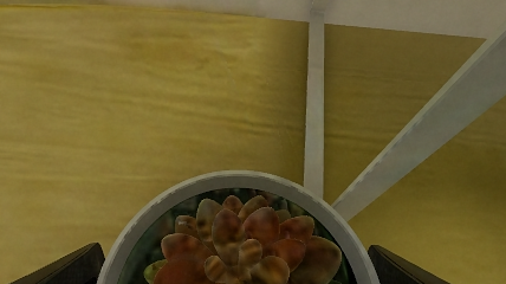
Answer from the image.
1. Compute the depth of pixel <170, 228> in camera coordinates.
110 mm
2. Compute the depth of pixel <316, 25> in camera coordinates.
231 mm
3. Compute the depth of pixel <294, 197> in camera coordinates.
108 mm
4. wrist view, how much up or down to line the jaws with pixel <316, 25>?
up: 78 mm
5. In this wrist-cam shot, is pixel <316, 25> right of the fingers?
yep
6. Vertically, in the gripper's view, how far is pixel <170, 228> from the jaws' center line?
up: 3 mm
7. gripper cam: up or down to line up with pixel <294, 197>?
up
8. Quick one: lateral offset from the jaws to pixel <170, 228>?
left: 25 mm
